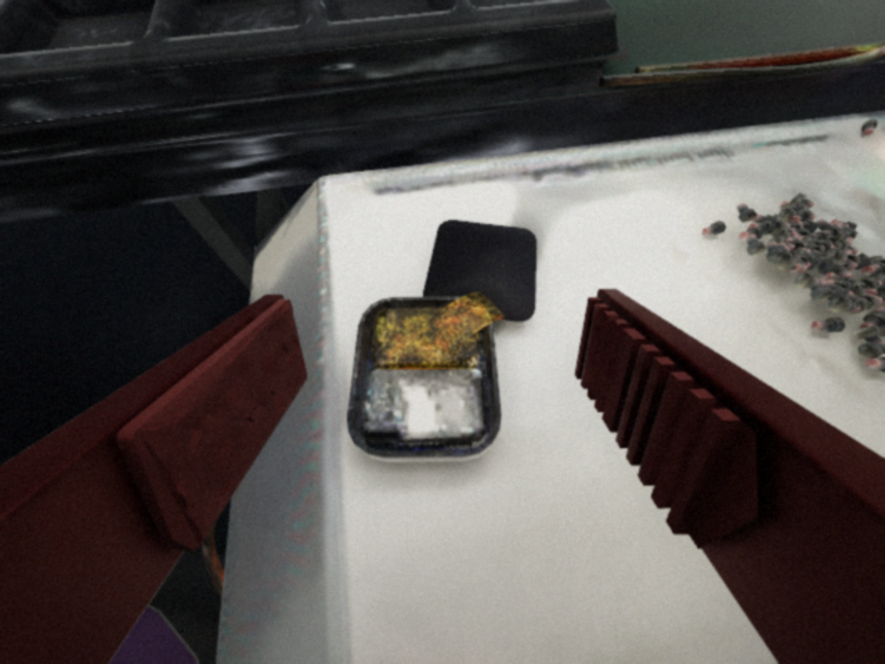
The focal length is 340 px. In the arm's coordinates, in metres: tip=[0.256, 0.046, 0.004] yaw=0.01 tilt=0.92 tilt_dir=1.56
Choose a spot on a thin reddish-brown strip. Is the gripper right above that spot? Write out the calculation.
Thin reddish-brown strip: at (793, 58)
Where the gripper would land: (440, 359)
Offset right in the picture ≈ 0.179 m
Offset up in the picture ≈ 0.164 m
Picture right, in the arm's axes = (cos(yaw), sin(yaw)) = (cos(0.01), sin(0.01)) = (1.000, 0.010)
Picture up, in the arm's axes = (-sin(yaw), cos(yaw)) = (-0.010, 1.000)
Move = offset right × picture right + offset up × picture up = 0.179 × (1.000, 0.010) + 0.164 × (-0.010, 1.000) = (0.177, 0.166) m
Target = tip + move = (0.256, 0.046) + (0.177, 0.166) = (0.433, 0.212) m
Distance to move = √(0.177² + 0.166²) = 0.243 m
Lined up (within 0.02 m)? 0.243 ≥ 0.02, so no
